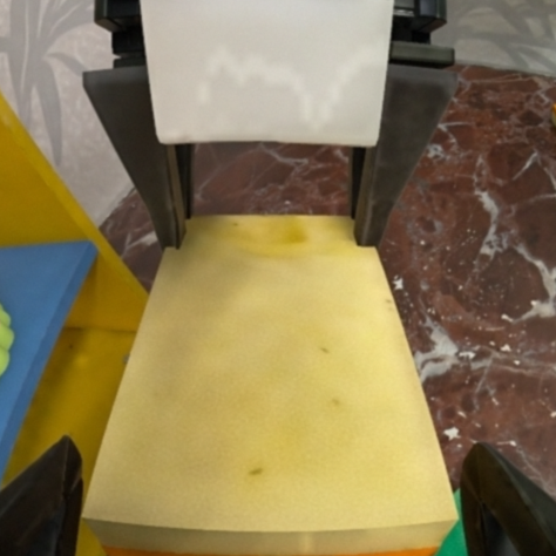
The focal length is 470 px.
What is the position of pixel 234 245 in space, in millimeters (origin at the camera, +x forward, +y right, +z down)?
(149, -14, -10)

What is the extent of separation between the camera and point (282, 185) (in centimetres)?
52.4

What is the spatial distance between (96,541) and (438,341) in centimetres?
31.9

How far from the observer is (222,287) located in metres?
0.131

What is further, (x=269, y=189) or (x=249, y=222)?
(x=269, y=189)

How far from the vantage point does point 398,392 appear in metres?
0.099

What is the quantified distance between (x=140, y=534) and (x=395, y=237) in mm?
392

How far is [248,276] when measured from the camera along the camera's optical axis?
0.136 meters

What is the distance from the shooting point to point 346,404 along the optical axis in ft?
0.318

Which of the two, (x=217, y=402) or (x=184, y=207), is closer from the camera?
(x=217, y=402)

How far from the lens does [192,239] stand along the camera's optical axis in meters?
0.152

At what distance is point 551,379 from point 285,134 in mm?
338

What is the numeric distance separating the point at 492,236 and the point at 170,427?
38.7cm

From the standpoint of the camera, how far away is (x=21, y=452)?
38.1 cm

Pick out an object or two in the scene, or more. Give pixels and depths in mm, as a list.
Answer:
- yellow cleaning sponge (300, 379): 103 mm

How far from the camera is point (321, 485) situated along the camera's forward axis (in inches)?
3.18

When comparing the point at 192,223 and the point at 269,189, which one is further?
the point at 269,189

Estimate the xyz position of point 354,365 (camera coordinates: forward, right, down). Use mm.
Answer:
(106, 18, 20)
